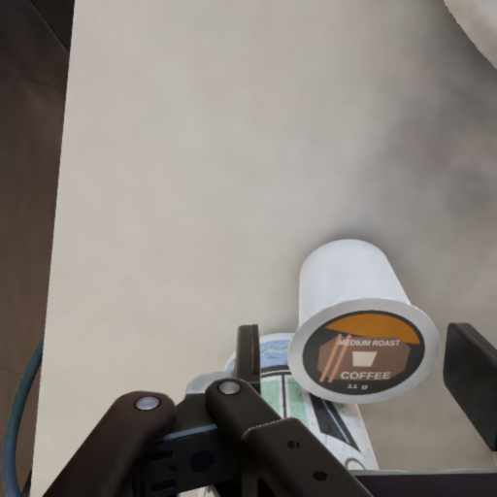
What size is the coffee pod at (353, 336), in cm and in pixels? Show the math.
Actual size ≈ 5.8 cm
Edge pixels: (302, 265), (396, 395)
Size in pixels = sqrt((396 - 302)^2 + (395 - 265)^2) = 160 px
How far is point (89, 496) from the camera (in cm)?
8.5
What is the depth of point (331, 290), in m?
0.171
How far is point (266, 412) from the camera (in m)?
0.108
